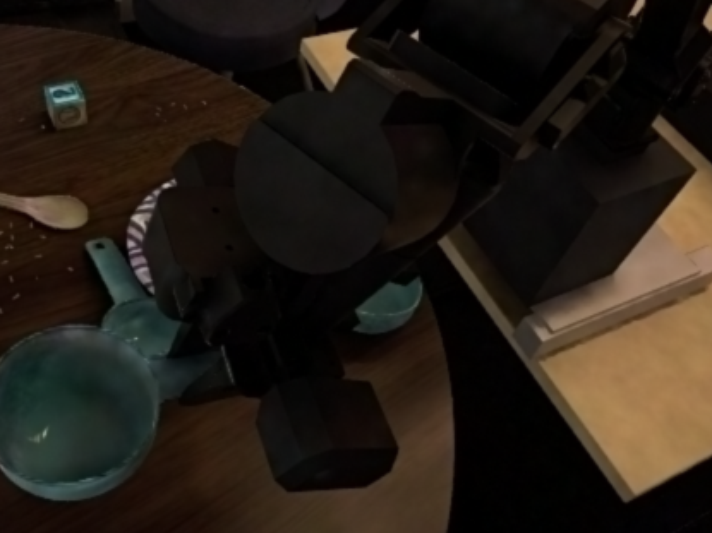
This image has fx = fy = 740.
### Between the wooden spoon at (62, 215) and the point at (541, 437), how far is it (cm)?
About 147.4 cm

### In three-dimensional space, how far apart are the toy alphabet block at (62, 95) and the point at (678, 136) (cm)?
About 98.8 cm

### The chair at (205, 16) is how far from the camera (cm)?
About 180.8 cm

